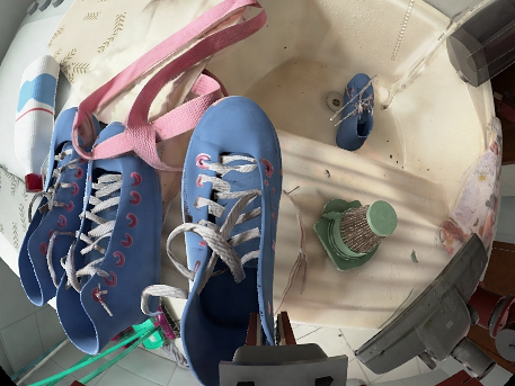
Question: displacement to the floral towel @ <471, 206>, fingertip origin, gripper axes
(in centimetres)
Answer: right by 37.8 centimetres / up by 2.9 centimetres / forward by 16.3 centimetres

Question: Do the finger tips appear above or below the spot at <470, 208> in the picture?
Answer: below

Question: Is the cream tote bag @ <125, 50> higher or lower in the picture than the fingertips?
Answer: higher

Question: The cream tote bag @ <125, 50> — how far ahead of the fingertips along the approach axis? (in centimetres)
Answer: about 14.2 centimetres

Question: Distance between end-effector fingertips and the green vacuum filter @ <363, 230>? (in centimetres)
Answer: about 16.0 centimetres

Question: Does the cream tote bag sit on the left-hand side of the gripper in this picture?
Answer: yes

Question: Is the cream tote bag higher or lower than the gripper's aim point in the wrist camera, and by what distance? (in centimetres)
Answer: up by 27.1 centimetres

